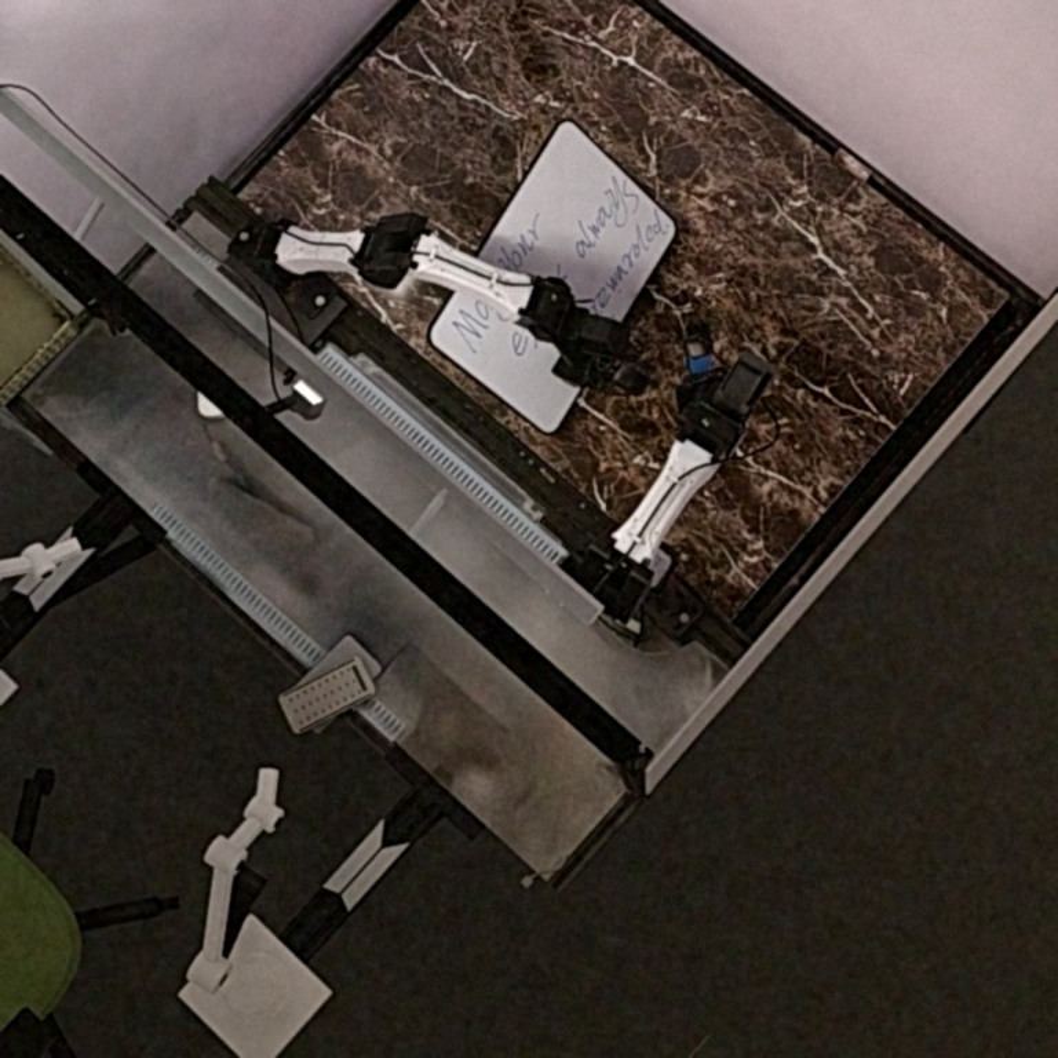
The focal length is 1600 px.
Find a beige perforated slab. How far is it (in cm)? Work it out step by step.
Pixel: (320, 689)
Edge pixels: (286, 716), (369, 673)
Size in pixels = √((369 − 286)² + (716 − 673)²) = 93 px
Real size ≈ 14.6 cm
Depth = focal length × real size / size in pixels = 1600 × 14.6 / 93 = 251.2 cm
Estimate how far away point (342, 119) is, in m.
2.745
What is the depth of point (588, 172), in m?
2.511
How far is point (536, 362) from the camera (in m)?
2.535
